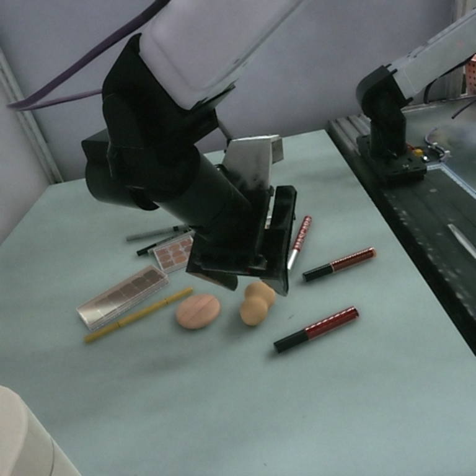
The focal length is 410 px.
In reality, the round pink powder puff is 5.7 centimeters wide.
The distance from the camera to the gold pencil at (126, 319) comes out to 54.4 centimeters.
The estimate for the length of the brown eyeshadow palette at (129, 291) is 12.7 centimeters.
